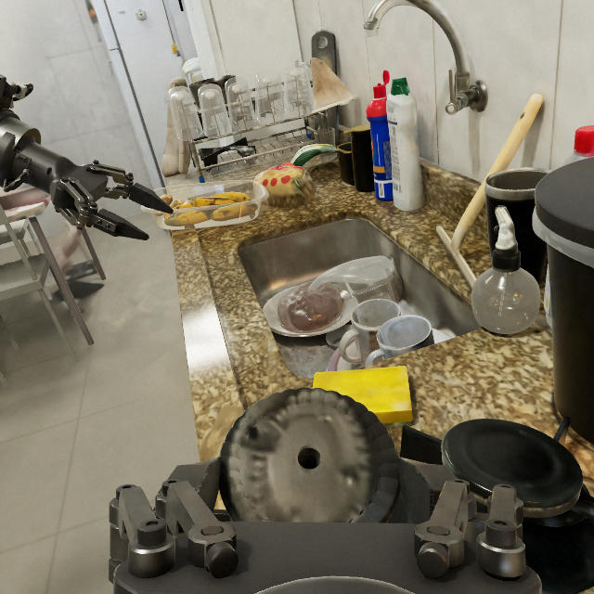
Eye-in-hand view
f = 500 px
Prompt: Teleop check — nudging the hand 30 cm forward, would it still be short of the black burner cap @ (534, 471)? True or false?
Response: False

Prompt: In the image from the wrist camera, what shift lines the gripper up on the black burner cap @ (534, 471) (cm)?
Response: 17.1 cm to the right, then 5.2 cm down

